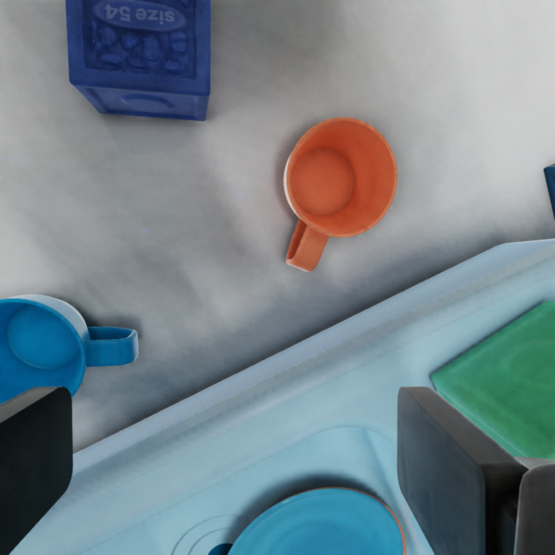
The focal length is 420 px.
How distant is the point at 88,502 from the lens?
140 millimetres

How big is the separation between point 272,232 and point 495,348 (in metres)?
0.129

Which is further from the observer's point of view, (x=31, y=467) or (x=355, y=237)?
(x=355, y=237)

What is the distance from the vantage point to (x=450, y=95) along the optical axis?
0.798 feet

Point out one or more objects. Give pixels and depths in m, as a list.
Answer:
- orange mug (329,169): 0.234 m

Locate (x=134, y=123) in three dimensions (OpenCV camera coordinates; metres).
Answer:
(-0.073, -0.078, 0.214)

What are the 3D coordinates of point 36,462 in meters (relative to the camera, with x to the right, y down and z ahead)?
(-0.044, 0.034, 0.077)

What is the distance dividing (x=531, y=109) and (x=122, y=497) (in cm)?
29.3

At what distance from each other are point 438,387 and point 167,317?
14.5 cm

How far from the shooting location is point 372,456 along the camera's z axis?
222mm

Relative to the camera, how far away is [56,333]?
0.220 metres

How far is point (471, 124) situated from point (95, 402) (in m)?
0.269

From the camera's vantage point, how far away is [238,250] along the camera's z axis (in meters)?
0.234

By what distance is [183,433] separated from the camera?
0.479 ft

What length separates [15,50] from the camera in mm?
199

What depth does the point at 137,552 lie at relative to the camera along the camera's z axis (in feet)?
0.695

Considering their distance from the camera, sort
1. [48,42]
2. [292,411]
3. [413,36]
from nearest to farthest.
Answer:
[292,411], [48,42], [413,36]

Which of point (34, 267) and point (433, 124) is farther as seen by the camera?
point (433, 124)
